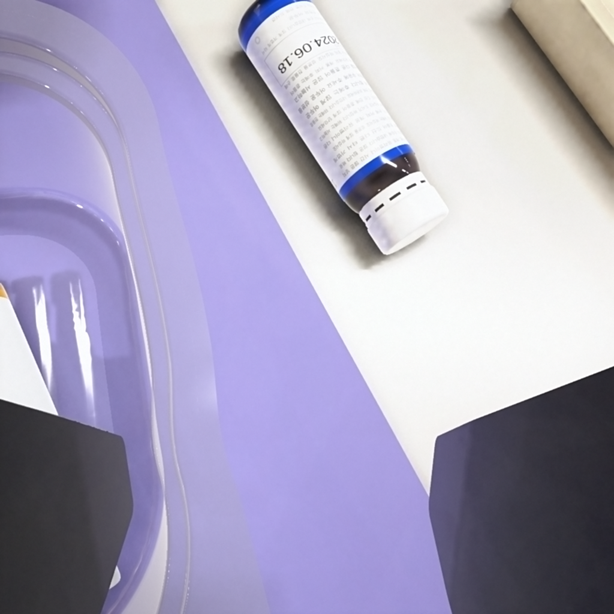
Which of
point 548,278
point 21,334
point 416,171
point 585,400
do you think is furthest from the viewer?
point 548,278

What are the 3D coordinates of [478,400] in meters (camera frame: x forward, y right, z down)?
(0.195, 0.049, 0.027)

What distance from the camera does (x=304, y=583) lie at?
174 mm

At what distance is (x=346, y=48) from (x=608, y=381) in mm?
197

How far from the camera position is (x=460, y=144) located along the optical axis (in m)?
0.213

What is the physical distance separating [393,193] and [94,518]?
0.430ft

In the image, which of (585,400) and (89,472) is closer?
(585,400)

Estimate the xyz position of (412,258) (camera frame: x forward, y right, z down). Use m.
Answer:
(0.202, 0.031, -0.014)

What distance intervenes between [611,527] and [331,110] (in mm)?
161

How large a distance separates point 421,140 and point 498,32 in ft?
0.162

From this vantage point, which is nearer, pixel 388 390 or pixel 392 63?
pixel 388 390

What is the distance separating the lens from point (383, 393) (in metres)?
0.191

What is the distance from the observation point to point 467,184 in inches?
8.28

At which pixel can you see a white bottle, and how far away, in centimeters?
[310, 84], 18.5 centimeters

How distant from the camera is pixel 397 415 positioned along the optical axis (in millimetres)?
190

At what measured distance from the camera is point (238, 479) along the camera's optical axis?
178mm

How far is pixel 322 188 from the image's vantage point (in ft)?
0.665

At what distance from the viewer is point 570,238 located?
21.2 centimetres
